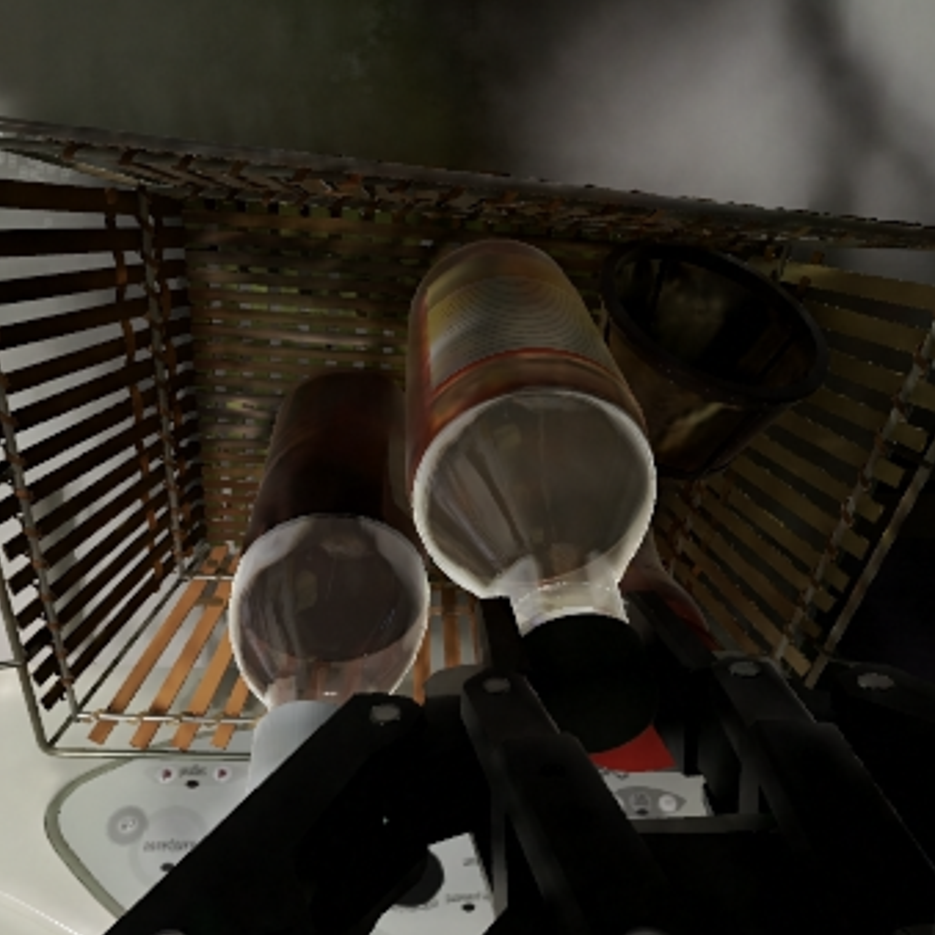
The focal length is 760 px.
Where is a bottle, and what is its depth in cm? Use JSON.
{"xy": [566, 484], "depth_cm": 17.8}
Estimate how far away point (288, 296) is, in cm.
31.5
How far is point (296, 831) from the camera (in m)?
0.092
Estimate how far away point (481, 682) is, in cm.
12.4
